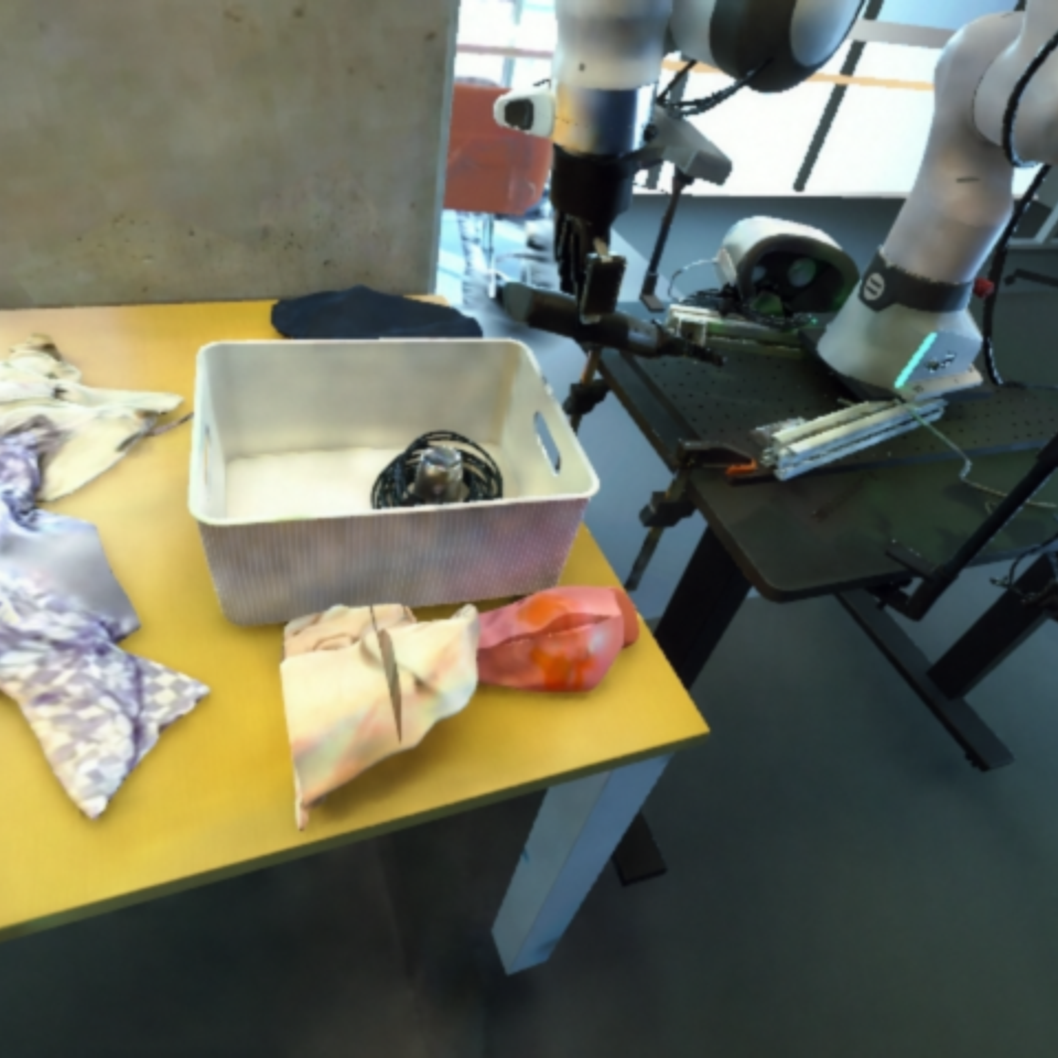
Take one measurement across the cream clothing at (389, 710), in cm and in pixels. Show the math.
True size ≈ 14.8 cm
Edges: (286, 721), (469, 702)
Apparent size = √((469 - 286)² + (721 - 702)²) = 184 px
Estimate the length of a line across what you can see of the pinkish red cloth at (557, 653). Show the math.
True size ≈ 10.5 cm
Edges: (557, 586), (557, 691)
Apparent size = 691 - 586 = 105 px
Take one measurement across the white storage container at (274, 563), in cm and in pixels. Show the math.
True size ≈ 39.3 cm
Edges: (189, 485), (594, 470)
Apparent size = √((594 - 189)² + (485 - 470)²) = 405 px
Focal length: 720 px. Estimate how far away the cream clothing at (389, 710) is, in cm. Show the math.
Depth = focal length × true size / apparent size = 720 × 14.8 / 184 = 57.9 cm
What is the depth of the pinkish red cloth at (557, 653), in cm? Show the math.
Depth = focal length × true size / apparent size = 720 × 10.5 / 105 = 72.0 cm
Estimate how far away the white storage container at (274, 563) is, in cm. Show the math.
Depth = focal length × true size / apparent size = 720 × 39.3 / 405 = 69.9 cm
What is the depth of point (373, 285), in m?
1.24
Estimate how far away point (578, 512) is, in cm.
71.1
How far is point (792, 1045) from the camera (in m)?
1.22
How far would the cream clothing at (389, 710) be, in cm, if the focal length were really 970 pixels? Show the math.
Depth = focal length × true size / apparent size = 970 × 14.8 / 184 = 78.0 cm
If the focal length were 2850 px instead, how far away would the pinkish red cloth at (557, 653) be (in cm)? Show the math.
Depth = focal length × true size / apparent size = 2850 × 10.5 / 105 = 285.0 cm
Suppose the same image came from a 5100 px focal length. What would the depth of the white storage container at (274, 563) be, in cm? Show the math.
Depth = focal length × true size / apparent size = 5100 × 39.3 / 405 = 494.9 cm
